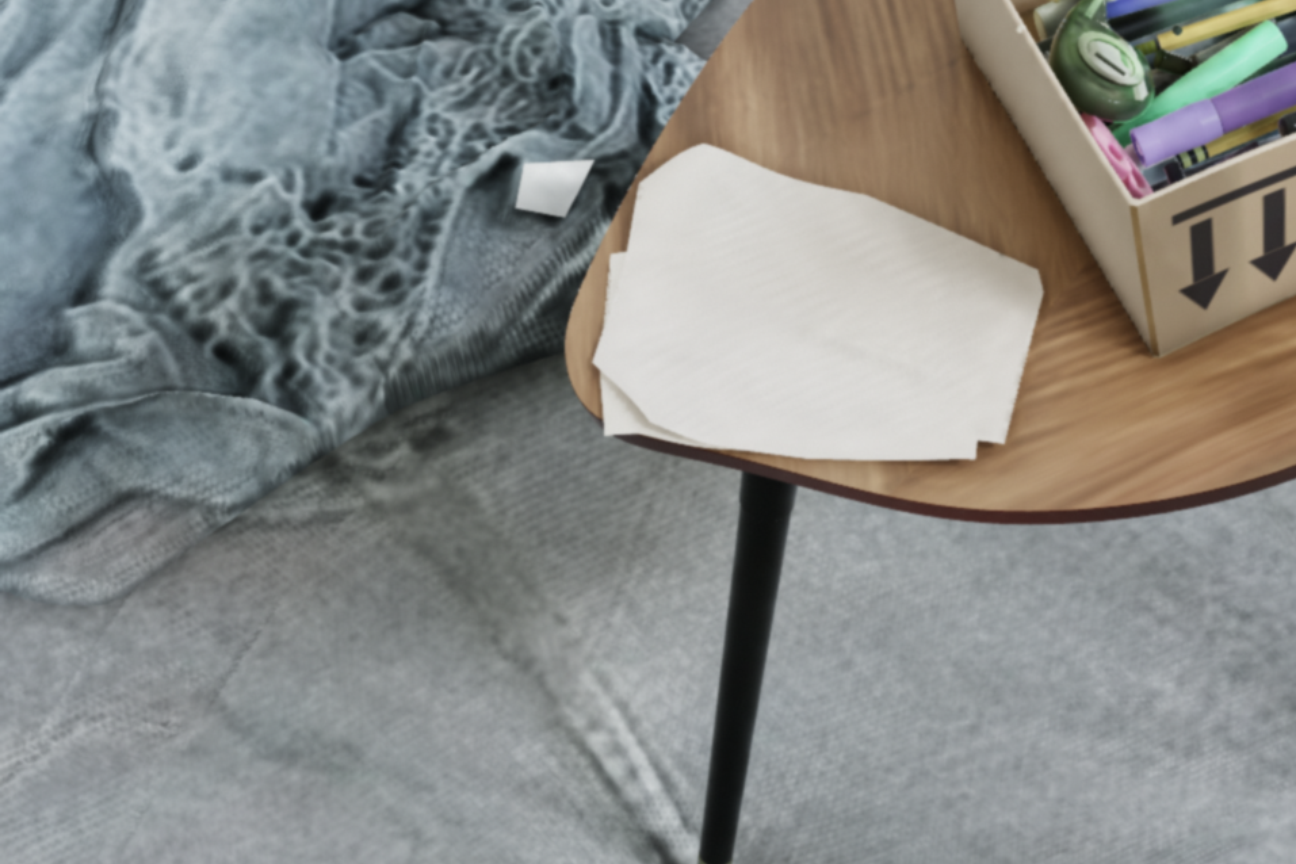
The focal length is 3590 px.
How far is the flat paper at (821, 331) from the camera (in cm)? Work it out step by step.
Actual span ≈ 18.8 cm
Endpoints: (608, 278), (1021, 381)
Apparent span = √((1021 − 608)² + (381 − 278)²) = 426 px
Distance from the camera = focal length × actual span / apparent span = 3590 × 18.8 / 426 = 158.4 cm
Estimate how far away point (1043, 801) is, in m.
1.883
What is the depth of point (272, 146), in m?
2.111
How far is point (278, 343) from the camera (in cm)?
204.5
